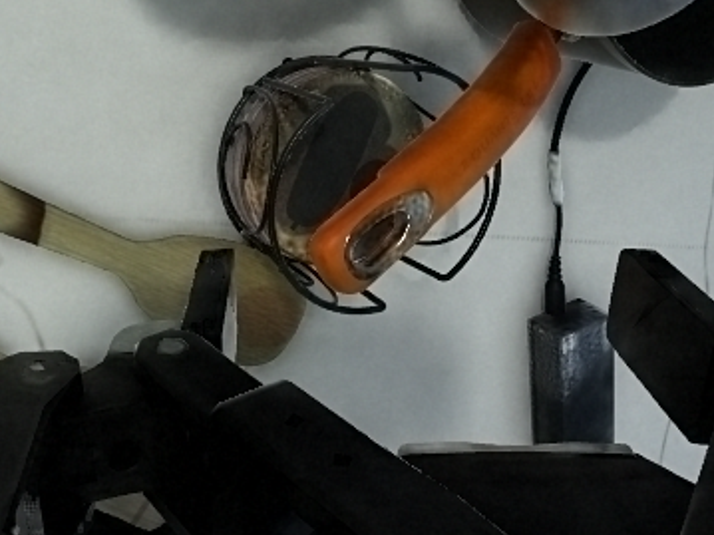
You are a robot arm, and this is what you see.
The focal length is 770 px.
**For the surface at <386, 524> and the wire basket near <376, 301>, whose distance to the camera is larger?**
The wire basket near <376, 301>

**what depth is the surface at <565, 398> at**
53.7 centimeters

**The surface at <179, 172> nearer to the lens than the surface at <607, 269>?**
Yep

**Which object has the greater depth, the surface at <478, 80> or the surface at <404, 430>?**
The surface at <404, 430>

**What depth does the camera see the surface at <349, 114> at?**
37.3 centimeters

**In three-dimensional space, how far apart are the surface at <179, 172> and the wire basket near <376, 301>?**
11.8 centimeters

